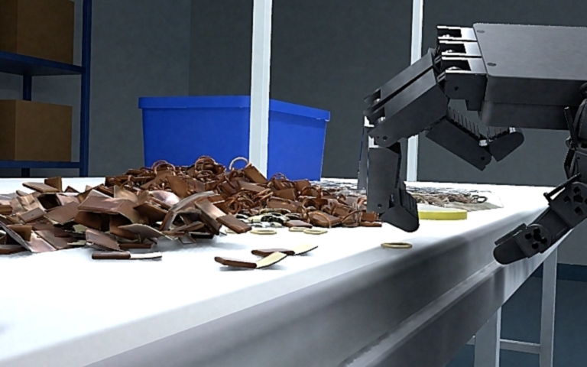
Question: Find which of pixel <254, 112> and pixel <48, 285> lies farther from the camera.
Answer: pixel <254, 112>

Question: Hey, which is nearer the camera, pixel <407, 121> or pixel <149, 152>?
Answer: pixel <407, 121>

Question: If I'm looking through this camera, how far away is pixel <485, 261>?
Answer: 68.7 centimetres

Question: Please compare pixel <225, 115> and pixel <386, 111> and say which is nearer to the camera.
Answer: pixel <386, 111>

